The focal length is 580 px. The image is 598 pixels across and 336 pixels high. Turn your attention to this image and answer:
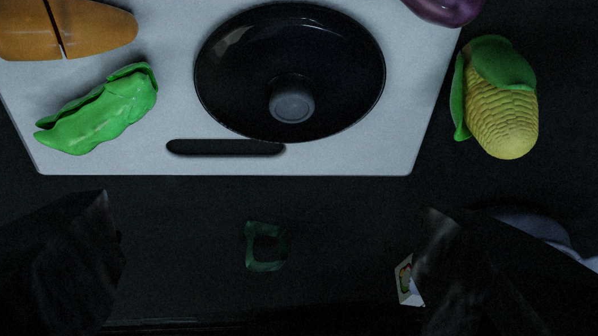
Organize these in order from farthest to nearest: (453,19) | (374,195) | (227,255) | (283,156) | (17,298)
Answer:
(227,255) → (374,195) → (283,156) → (453,19) → (17,298)

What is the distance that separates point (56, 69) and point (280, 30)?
13.9cm

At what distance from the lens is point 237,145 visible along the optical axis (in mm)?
416

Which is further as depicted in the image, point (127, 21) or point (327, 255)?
point (327, 255)

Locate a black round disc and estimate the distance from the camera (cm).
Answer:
[268, 58], 32.6 cm

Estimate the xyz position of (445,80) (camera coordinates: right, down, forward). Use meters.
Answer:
(0.093, -0.056, 0.371)

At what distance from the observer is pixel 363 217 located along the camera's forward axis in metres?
0.502

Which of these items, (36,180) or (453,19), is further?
(36,180)

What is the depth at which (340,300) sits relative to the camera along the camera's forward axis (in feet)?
2.103

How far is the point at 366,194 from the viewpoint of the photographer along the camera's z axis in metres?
0.473

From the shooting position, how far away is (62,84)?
0.352m

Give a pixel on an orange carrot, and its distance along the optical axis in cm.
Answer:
(23, 13), 27.6 cm

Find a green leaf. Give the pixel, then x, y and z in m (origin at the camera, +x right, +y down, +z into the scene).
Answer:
[505,61], at (0.110, -0.057, 0.312)

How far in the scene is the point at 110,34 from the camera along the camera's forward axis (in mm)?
294

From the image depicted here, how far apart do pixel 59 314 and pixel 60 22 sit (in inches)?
9.09

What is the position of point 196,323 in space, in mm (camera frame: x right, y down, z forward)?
(-121, 184, 682)

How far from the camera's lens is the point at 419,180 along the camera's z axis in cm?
45.9

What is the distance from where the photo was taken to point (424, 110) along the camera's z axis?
38.5 cm

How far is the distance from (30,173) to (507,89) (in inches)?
13.46

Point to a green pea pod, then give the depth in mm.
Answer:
(111, 113), 331 mm

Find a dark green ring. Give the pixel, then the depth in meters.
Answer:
(279, 233), 0.516 meters

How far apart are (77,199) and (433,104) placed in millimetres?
313
